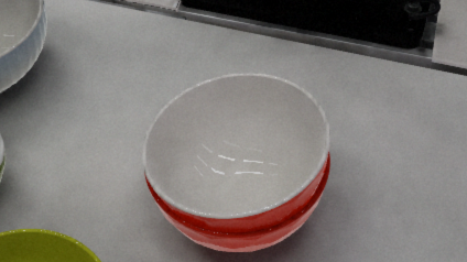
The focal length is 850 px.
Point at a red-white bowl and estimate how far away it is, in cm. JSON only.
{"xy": [252, 156], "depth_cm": 55.4}
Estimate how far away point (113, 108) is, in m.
0.632
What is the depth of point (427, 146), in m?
0.589
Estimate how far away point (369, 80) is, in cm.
63.6
